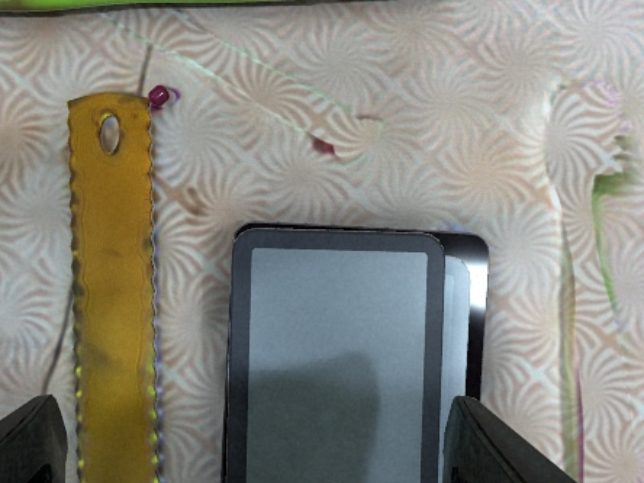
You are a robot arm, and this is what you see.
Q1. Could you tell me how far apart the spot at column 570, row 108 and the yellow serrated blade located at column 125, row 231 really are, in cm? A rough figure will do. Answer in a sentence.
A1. They're about 14 cm apart.

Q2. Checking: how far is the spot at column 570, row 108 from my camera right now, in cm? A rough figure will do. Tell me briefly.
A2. Depth: 16 cm.

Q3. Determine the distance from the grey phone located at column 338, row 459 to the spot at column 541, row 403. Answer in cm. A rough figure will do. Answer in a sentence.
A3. It's about 7 cm.

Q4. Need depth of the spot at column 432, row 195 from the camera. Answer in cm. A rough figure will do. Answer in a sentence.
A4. Its depth is about 16 cm.

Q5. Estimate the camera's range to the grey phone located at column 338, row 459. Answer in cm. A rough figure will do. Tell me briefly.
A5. Roughly 13 cm.

